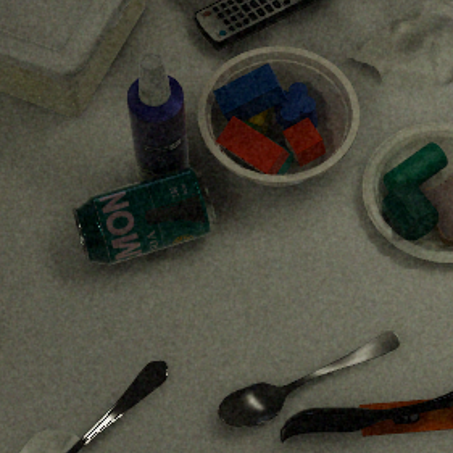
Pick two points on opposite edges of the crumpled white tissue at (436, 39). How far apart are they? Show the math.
Real span: about 9.4 cm
Opposite edges: (430, 91), (442, 0)
Apparent span = sqrt((442 - 430)^2 + (91 - 0)^2) = 92 px
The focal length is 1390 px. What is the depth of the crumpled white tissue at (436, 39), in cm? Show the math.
Distance from the camera = focal length * real span / apparent span = 1390 * 9.4 / 92 = 142.0 cm
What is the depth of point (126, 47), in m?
1.43
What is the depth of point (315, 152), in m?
1.34
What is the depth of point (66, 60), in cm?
127.7
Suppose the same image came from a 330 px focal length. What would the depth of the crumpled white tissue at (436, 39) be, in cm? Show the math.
Distance from the camera = focal length * real span / apparent span = 330 * 9.4 / 92 = 33.7 cm
